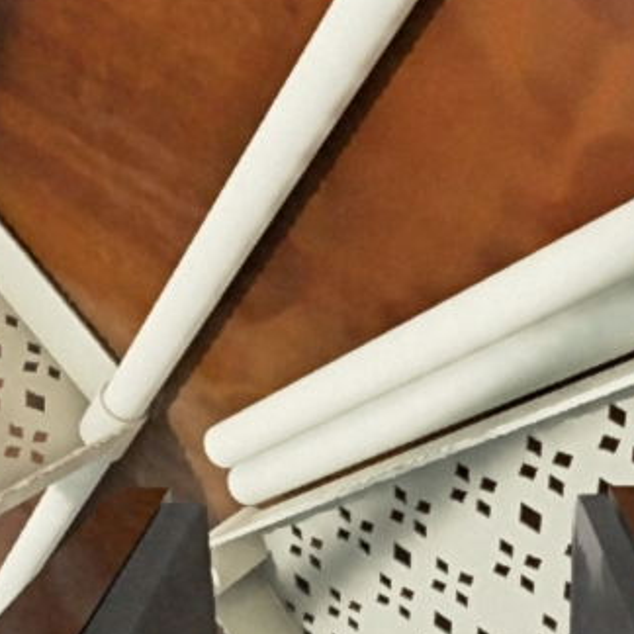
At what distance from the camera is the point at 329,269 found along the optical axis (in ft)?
0.974

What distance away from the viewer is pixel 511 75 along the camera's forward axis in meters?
0.237

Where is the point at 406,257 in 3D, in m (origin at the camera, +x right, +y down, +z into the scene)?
(0.025, -0.016, 0.276)

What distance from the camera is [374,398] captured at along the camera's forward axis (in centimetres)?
28.8

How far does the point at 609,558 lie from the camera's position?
0.059m

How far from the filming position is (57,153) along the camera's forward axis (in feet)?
1.184

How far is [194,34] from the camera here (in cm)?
29.8

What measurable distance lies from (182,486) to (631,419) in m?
0.205

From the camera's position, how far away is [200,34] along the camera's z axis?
0.297 metres

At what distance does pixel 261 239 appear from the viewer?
0.311 meters

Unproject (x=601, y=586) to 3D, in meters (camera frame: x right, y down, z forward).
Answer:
(0.018, 0.017, 0.061)

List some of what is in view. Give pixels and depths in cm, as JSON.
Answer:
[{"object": "white rod", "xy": [496, 314], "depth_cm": 24.4}]
